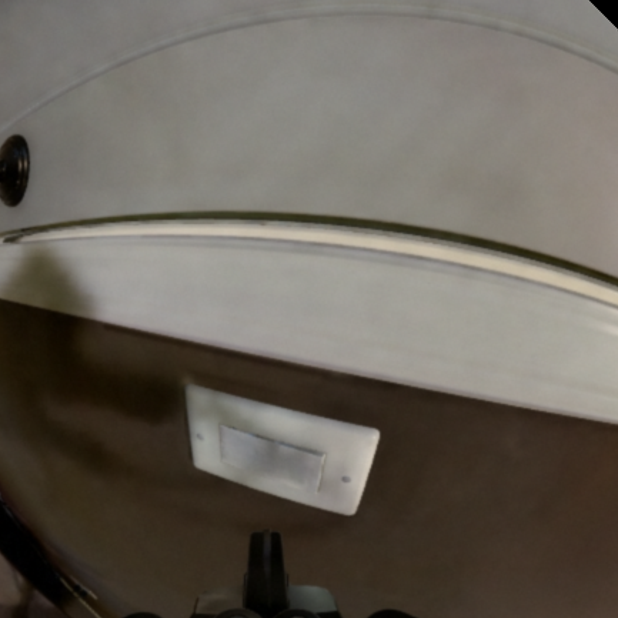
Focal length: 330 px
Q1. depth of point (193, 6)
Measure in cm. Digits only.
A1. 11.7

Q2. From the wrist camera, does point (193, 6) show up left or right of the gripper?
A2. left

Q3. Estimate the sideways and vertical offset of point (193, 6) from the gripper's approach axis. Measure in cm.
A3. left: 4.2, up: 27.1

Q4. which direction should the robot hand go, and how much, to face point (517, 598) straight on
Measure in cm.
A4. right: 22.4, down: 15.5

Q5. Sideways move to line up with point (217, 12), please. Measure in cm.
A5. left: 2.6

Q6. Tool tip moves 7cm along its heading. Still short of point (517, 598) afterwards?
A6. Nope.

